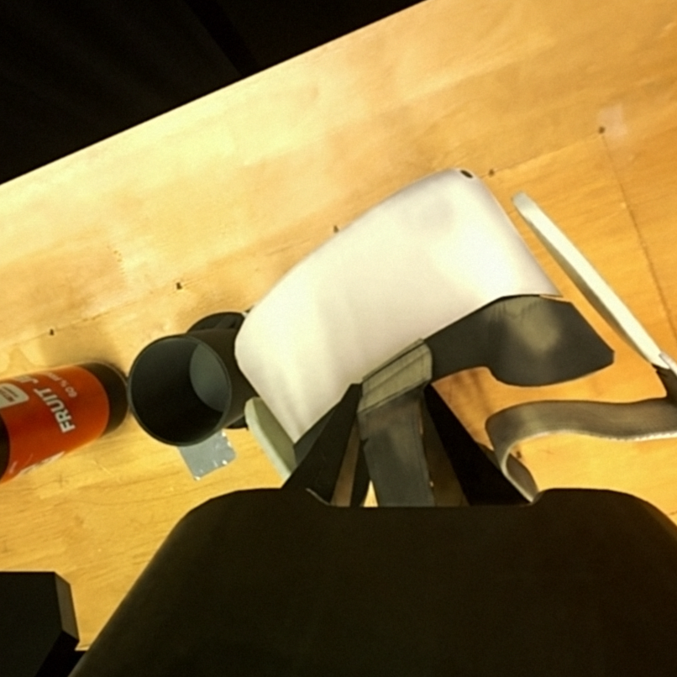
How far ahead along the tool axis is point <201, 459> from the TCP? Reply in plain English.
Counting only the direction the gripper points, point <201, 459> is ahead of the jaw tips by 8.5 cm.
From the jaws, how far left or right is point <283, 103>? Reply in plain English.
Laterally, point <283, 103> lies away from the gripper tips by 8.4 cm left.
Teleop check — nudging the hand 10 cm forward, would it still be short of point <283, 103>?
Yep.
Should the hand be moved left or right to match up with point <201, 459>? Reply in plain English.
Relative to my fingers, point <201, 459> is on my left.
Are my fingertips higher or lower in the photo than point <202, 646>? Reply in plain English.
In the photo, the fingertips appear higher than point <202, 646>.
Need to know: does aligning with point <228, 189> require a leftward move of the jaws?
Yep.
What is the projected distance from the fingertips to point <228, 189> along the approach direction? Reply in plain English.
Along the tool axis, point <228, 189> sits beyond the tool tip by 20.3 cm.
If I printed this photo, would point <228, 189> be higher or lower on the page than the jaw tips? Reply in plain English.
Point <228, 189> is higher in the photo.
